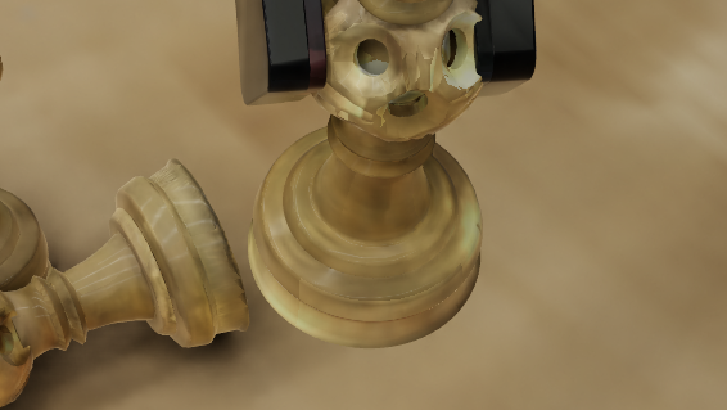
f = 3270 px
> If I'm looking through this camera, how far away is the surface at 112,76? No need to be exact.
About 55 cm
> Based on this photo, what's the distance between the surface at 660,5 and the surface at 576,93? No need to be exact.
About 3 cm
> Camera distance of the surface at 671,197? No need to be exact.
About 52 cm
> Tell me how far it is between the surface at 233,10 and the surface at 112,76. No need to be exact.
About 3 cm
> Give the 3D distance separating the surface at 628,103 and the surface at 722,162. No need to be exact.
About 2 cm
